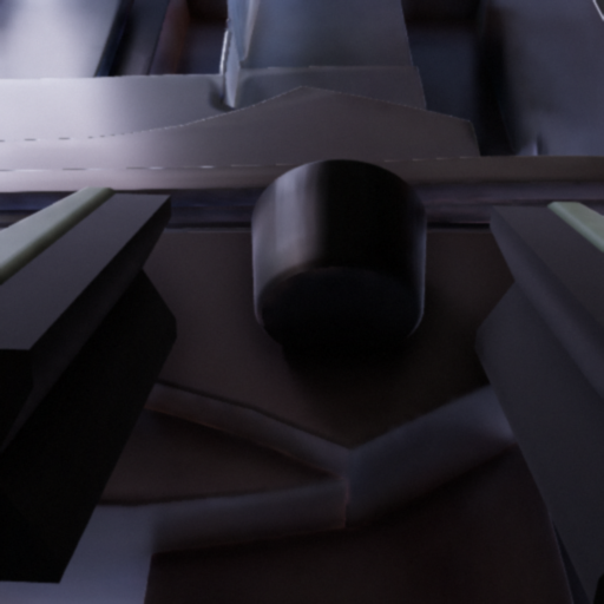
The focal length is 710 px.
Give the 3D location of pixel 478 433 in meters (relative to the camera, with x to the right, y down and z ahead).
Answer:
(0.030, 0.022, 0.120)

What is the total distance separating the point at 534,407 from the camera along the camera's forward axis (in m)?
0.078

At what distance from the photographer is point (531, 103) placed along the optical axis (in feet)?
0.797

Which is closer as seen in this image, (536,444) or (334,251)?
(536,444)

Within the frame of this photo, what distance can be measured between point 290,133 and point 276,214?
54 millimetres

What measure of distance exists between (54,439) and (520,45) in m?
0.240

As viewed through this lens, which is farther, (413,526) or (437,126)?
(437,126)

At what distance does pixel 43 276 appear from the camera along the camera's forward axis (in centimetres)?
6.5

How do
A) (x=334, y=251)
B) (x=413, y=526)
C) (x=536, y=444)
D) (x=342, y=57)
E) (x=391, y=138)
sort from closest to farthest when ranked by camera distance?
(x=536, y=444) → (x=334, y=251) → (x=413, y=526) → (x=391, y=138) → (x=342, y=57)

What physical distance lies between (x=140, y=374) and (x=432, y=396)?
0.151 feet

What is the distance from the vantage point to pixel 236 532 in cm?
11.8

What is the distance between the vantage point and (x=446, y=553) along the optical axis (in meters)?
0.119

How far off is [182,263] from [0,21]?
0.676 feet

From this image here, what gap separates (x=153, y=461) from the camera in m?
0.111

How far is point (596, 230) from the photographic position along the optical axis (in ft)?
0.267

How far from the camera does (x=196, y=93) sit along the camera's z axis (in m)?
0.195

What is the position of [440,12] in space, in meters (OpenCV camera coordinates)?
(0.064, -0.133, 0.326)
